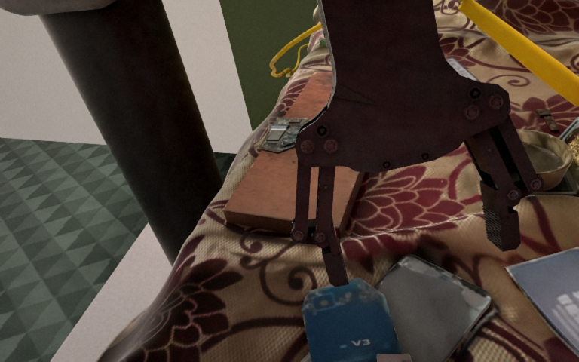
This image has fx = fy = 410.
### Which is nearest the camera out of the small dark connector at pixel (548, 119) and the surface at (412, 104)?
the surface at (412, 104)

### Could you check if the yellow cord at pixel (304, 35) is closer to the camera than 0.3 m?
nope

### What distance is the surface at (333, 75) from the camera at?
0.187 m

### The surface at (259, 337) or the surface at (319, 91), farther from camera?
the surface at (319, 91)

